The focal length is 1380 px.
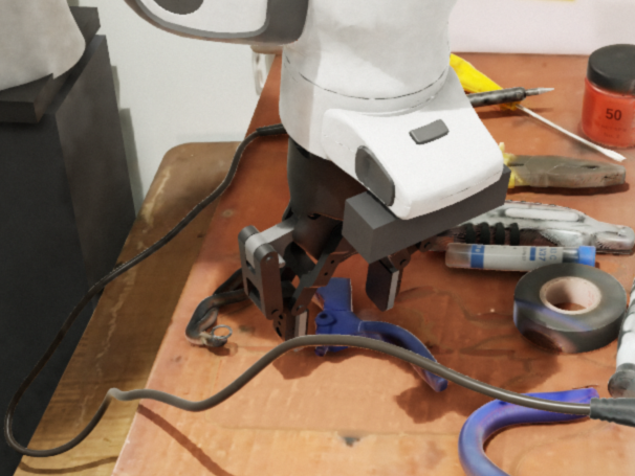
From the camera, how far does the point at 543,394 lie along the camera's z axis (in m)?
0.804

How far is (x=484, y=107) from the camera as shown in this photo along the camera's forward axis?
110.3 centimetres

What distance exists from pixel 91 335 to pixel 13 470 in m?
0.343

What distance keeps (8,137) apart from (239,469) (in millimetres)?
478

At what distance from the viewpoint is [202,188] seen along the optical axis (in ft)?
4.251

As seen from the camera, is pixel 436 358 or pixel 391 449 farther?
pixel 436 358

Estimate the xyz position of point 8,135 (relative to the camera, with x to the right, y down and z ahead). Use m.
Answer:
(-0.259, -0.086, 1.158)

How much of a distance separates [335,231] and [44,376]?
2.015 ft

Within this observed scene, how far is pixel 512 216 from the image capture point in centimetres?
94.2

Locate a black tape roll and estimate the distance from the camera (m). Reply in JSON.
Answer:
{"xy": [603, 325], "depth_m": 0.847}

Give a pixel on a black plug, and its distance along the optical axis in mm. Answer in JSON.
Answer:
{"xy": [609, 411], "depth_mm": 583}

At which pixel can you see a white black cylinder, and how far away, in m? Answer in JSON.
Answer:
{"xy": [633, 370], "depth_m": 0.810}

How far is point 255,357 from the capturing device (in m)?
0.871

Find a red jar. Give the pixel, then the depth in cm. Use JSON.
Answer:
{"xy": [610, 112], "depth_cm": 102.6}

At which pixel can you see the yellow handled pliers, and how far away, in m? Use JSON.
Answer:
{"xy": [556, 168], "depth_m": 0.988}

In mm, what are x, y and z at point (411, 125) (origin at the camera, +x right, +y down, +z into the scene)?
(48, -57, 699)

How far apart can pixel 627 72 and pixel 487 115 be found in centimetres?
12.4

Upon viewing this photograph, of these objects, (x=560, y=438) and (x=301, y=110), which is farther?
(x=560, y=438)

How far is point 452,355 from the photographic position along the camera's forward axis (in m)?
0.862

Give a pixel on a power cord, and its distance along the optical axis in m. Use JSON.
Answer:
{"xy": [498, 393], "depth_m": 0.599}

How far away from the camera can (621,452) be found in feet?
2.577

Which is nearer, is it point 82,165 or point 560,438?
point 560,438

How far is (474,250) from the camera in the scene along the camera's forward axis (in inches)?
36.31
